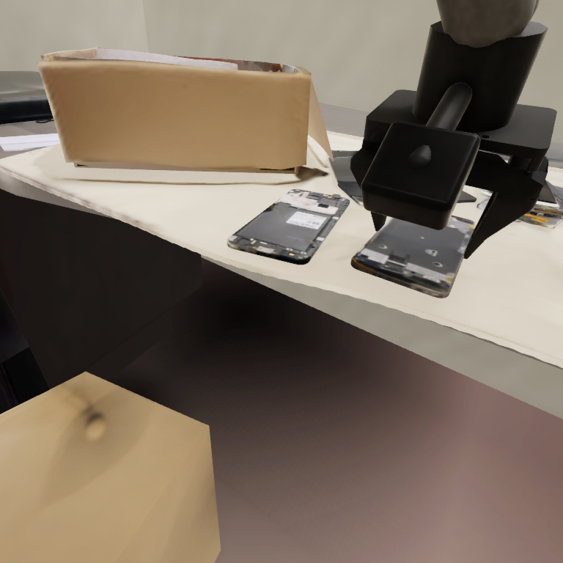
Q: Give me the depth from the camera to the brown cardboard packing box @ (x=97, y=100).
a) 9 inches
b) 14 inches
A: b) 14 inches
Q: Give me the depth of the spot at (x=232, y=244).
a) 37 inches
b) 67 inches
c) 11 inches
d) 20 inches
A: c) 11 inches
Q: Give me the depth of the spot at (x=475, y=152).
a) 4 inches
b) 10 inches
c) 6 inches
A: c) 6 inches
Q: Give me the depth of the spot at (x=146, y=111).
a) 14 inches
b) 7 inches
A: a) 14 inches
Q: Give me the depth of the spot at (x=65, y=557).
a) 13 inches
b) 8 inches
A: a) 13 inches
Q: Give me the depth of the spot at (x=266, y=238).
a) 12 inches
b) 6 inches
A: a) 12 inches
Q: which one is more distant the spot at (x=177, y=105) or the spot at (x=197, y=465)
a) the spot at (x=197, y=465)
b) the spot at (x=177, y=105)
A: a) the spot at (x=197, y=465)
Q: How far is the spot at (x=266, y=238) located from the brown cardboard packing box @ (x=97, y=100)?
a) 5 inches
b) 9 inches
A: b) 9 inches
